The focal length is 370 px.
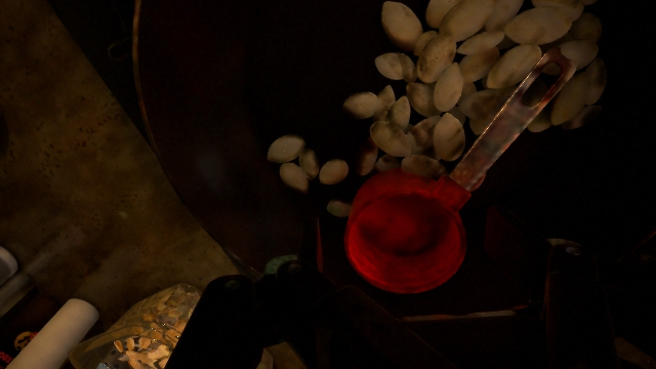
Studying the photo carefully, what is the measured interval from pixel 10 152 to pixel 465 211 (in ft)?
1.170

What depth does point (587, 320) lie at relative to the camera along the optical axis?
0.261 ft

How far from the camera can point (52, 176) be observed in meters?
0.314

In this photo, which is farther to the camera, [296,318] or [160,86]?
[160,86]

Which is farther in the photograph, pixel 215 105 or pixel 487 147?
pixel 215 105

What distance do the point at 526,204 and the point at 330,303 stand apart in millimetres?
128

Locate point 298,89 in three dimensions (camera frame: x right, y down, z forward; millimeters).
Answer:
(-13, -43, 169)

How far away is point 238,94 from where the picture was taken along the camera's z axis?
0.171 m

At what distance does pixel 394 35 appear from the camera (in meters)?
0.147

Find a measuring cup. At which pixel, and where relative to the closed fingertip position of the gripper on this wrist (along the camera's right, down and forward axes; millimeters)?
[404, 223], offset (7, 2, 22)

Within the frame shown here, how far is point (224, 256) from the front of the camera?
0.334m

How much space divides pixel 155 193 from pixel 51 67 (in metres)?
0.113

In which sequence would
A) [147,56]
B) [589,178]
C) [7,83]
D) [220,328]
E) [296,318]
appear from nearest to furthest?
[220,328]
[296,318]
[147,56]
[589,178]
[7,83]

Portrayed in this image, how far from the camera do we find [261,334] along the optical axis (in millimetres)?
110

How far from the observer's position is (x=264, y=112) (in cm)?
17.7

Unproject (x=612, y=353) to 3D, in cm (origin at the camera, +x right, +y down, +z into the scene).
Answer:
(5.5, 3.3, 7.2)

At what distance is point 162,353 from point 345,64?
34.9 centimetres

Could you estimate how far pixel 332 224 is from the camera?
7.97 inches
